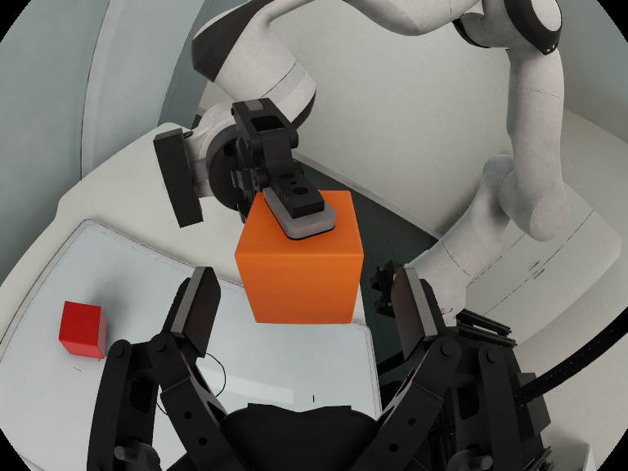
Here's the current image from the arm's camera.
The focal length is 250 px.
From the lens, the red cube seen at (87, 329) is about 0.184m away.
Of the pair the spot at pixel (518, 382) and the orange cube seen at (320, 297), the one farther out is the spot at pixel (518, 382).
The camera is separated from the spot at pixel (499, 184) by 0.386m.
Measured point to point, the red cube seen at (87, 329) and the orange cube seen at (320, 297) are 0.270m apart.
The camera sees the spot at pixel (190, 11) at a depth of 0.446m.
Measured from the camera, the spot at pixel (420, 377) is 0.067m away.
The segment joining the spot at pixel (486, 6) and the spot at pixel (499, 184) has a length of 0.318m.
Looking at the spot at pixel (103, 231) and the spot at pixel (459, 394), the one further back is the spot at pixel (103, 231).
